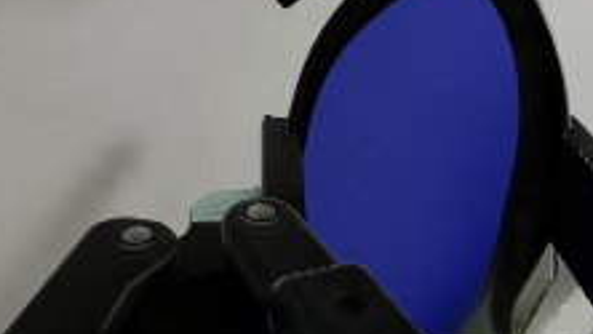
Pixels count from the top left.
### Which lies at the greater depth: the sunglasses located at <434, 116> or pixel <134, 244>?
sunglasses located at <434, 116>

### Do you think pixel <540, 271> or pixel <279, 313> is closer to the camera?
pixel <279, 313>

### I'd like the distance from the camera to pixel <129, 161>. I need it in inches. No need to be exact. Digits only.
8

